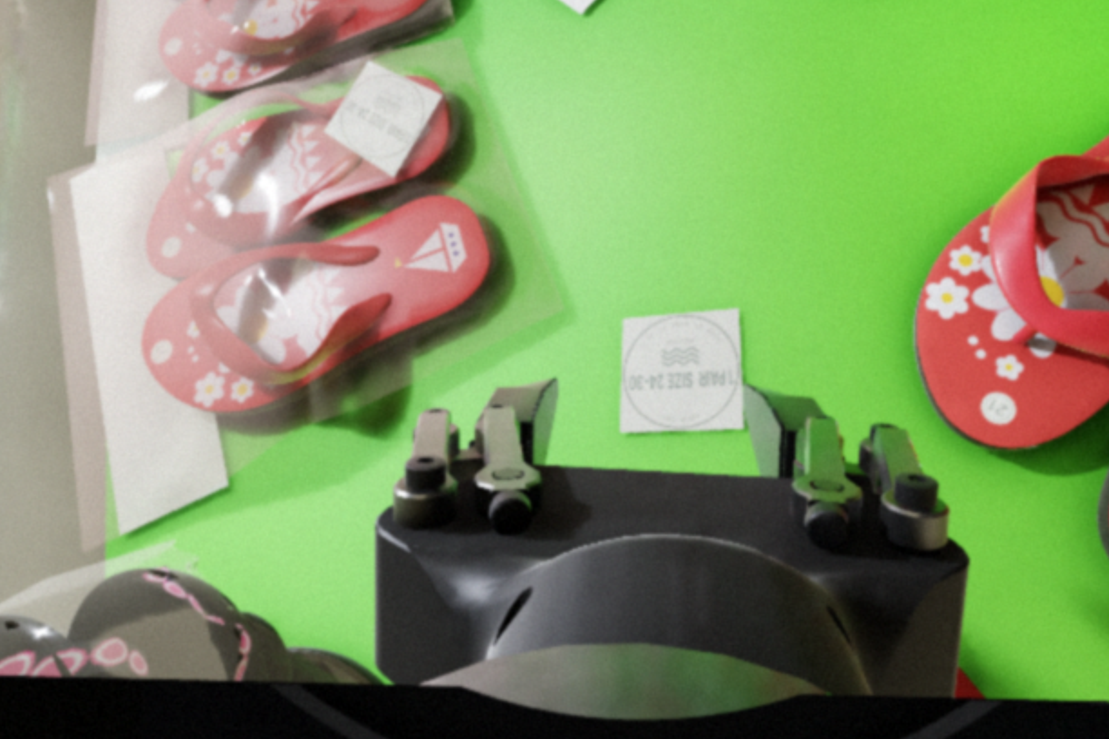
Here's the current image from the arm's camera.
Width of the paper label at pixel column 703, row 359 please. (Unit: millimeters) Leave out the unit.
49
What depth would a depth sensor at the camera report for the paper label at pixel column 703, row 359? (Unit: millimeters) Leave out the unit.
321
